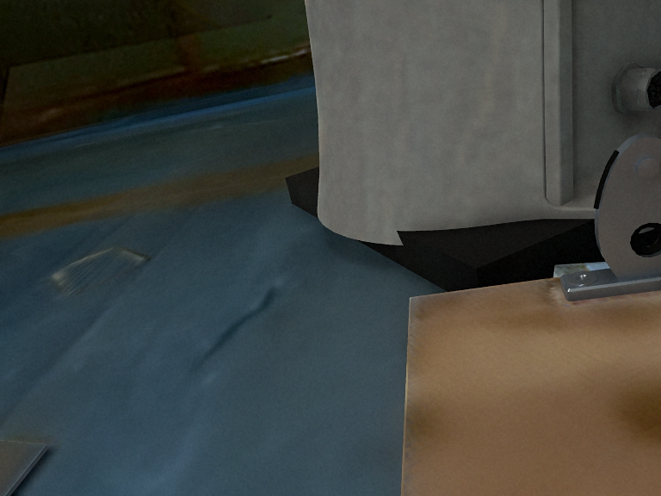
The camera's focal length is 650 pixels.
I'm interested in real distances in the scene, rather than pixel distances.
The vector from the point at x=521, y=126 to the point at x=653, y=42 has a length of six centimetres.
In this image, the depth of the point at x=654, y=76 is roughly twenty-two centimetres.
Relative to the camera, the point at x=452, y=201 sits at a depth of twenty-three centimetres.
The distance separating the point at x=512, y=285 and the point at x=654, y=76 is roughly eleven centimetres.
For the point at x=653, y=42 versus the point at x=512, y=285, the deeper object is the point at x=653, y=42.
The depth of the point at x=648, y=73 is twenty-two centimetres.
